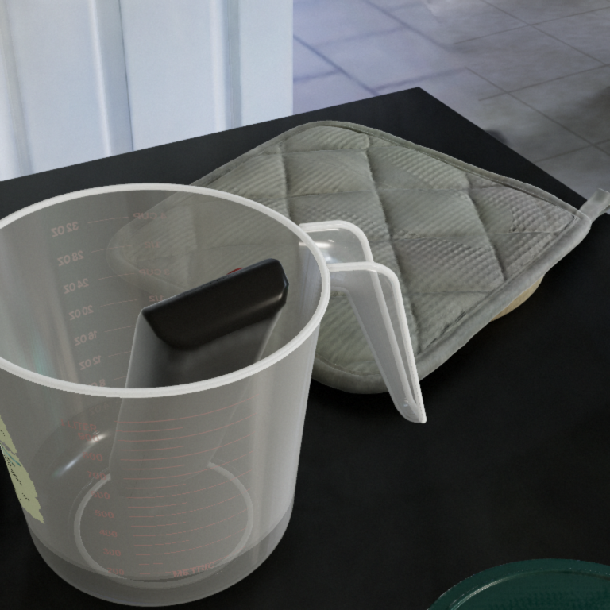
1. How far from the camera would you say the spot at column 360, row 136 is?
The spot at column 360, row 136 sits about 0.696 m away.
2. Answer this for the image: the spot at column 414, row 209 closer to the camera than the spot at column 317, row 513? Reply YES or NO.
NO
3. Give me the direct distance from the spot at column 414, row 209 to the spot at column 448, row 428.
Roughly 0.166 m in a straight line.
4. What's the camera's distance to the spot at column 574, row 253?
It's 0.621 m away.
5. Do you think the spot at column 473, row 136 or the spot at column 448, row 428 is closer to the camera?
Closer: the spot at column 448, row 428
6. Can you tell how far the spot at column 399, row 505 is from the camera?
Estimated at 0.458 m.
